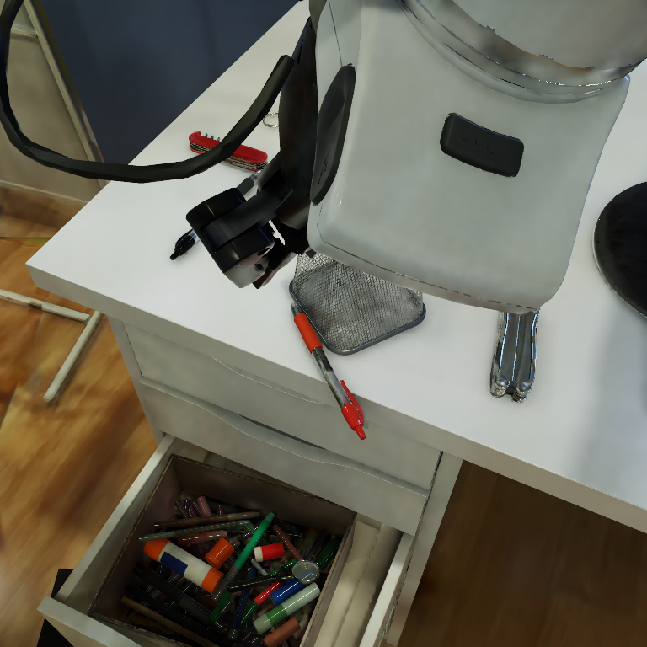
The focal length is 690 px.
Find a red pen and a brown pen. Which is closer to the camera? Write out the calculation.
Red pen: at (352, 417), depth ≈ 52.0 cm
Brown pen: at (243, 516), depth ≈ 81.8 cm
Compare the depths: 52.0 < 81.8
Closer to the camera: red pen
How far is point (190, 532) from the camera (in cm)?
78.6
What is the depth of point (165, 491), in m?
0.811
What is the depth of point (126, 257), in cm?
63.4
